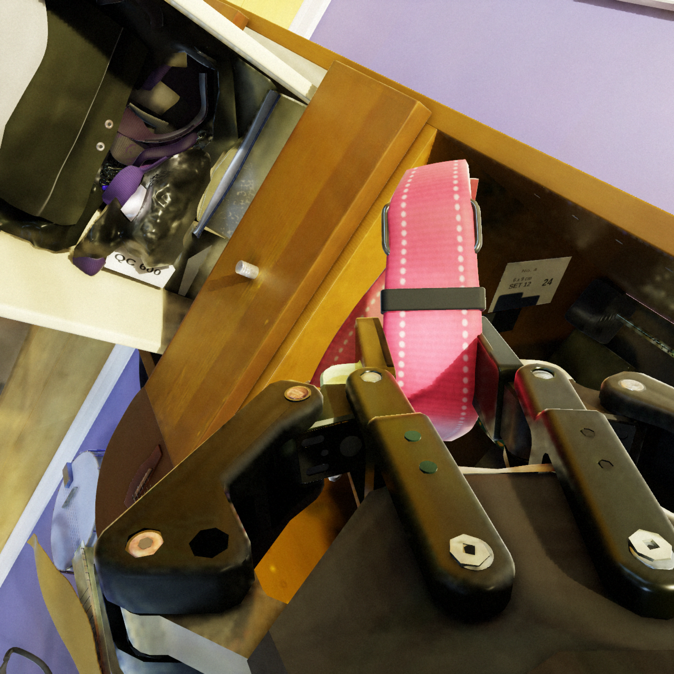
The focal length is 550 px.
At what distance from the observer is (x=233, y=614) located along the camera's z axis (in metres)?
0.08

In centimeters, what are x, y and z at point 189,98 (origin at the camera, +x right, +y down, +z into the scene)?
(-15.4, -24.9, 57.2)

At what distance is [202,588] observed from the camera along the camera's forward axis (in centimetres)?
7.8

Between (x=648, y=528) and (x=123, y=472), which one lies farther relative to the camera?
(x=123, y=472)

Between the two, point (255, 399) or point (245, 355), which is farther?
point (245, 355)

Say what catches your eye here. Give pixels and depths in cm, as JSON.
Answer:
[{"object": "small card", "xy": [518, 289], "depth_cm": 51.5}, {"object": "cabinet drawer", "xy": [197, 395], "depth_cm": 47.1}]

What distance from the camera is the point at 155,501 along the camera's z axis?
90mm

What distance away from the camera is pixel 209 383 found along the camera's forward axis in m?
0.46

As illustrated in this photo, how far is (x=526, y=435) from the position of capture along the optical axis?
0.13 metres

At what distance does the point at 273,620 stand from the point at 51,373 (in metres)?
1.71

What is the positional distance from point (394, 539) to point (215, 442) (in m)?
0.04

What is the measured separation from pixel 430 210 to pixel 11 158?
446 mm

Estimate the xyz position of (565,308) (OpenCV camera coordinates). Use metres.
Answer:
(0.243, -0.030, 0.579)

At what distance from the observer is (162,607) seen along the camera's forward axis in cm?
7.9

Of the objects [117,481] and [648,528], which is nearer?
[648,528]

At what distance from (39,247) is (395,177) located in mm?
405

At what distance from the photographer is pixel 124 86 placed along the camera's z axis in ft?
1.69

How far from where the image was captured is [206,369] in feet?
1.54
